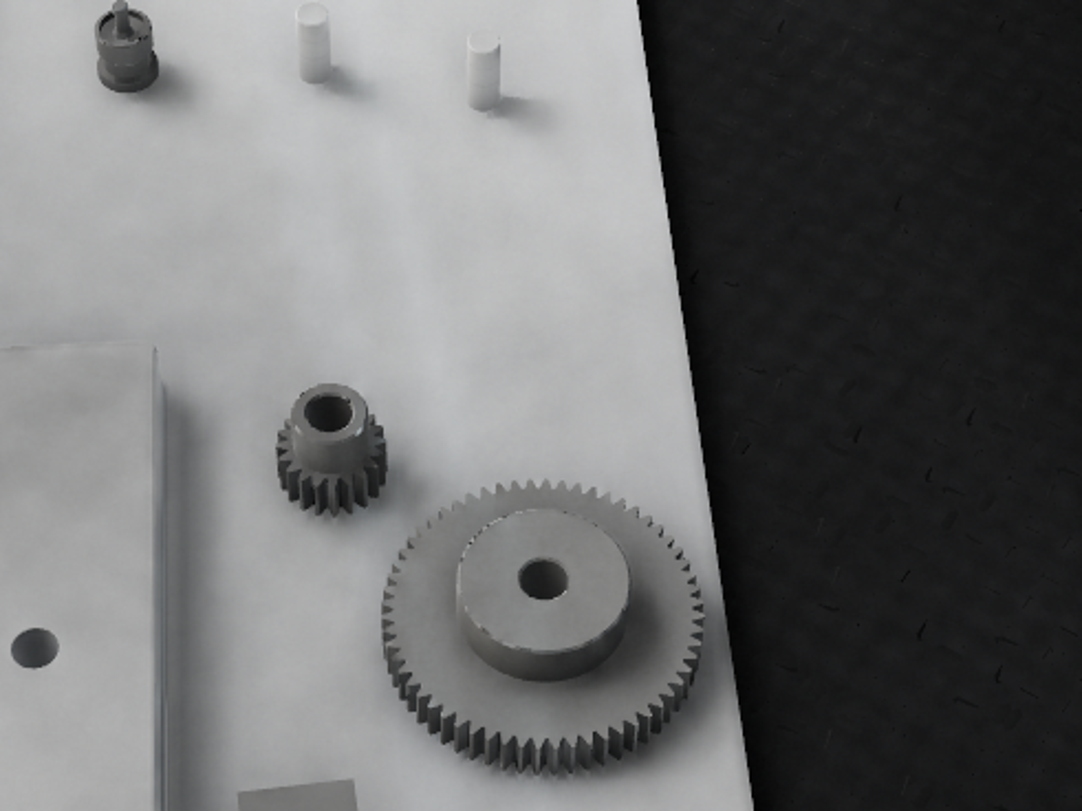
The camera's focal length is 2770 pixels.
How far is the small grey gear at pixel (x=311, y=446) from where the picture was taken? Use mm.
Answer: 551 mm.
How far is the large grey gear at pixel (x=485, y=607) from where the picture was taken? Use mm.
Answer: 525 mm.
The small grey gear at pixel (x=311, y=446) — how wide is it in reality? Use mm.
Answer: Just about 22 mm.
